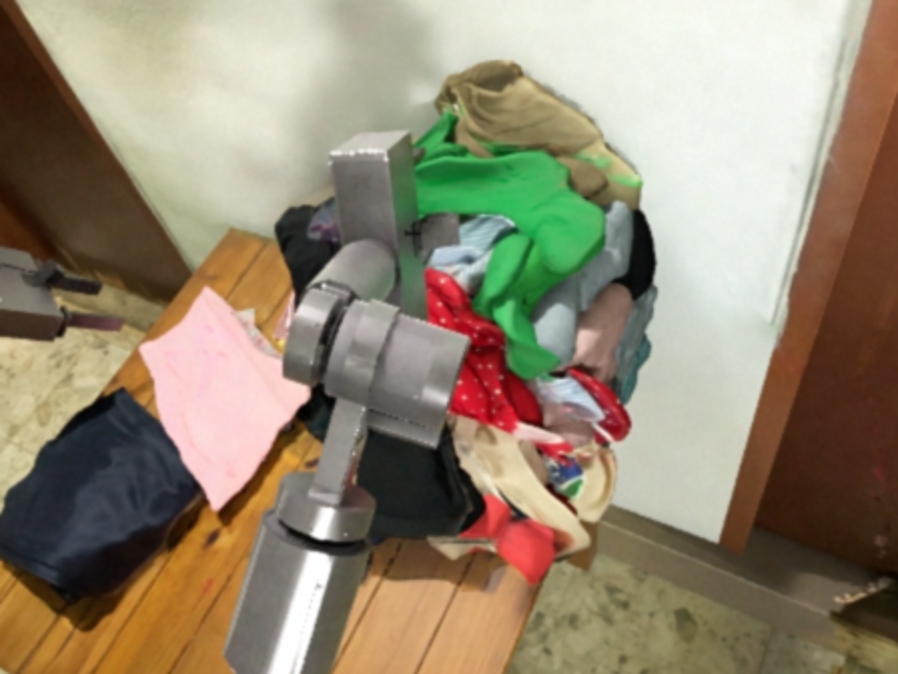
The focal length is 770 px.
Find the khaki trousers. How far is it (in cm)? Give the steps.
Position in the image: (488, 131)
Opposite edges: (441, 87), (625, 161)
Size in the image = √((625 − 441)² + (161 − 87)²) = 198 px
Physical size ≈ 22.6 cm
Depth = focal length × physical size / size in the image = 770 × 22.6 / 198 = 87.9 cm
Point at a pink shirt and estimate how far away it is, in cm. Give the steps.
Position in the image: (247, 410)
Opposite edges: (170, 436), (258, 350)
Size in the image = √((258 − 170)² + (436 − 350)²) = 123 px
Physical size ≈ 18.1 cm
Depth = focal length × physical size / size in the image = 770 × 18.1 / 123 = 113.3 cm
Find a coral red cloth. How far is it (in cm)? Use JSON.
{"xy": [534, 552], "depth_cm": 99.3}
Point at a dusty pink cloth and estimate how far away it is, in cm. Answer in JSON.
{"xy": [594, 346], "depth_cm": 86.2}
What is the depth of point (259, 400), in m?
1.152
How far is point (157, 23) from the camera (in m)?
1.062
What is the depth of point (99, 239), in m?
2.077
